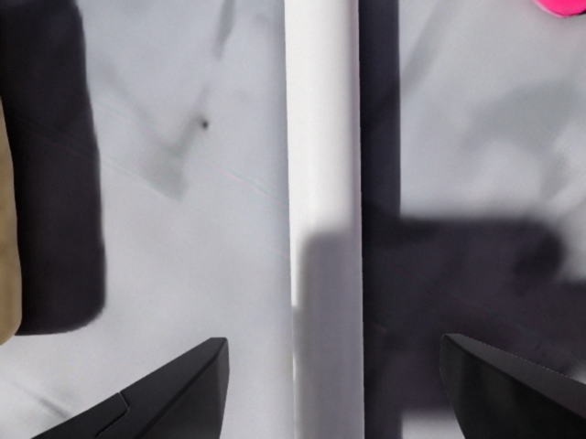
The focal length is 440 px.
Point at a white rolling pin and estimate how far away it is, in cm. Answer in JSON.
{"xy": [312, 154], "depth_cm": 11.2}
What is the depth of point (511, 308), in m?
0.14
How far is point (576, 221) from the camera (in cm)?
13.3
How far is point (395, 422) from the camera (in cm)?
13.7
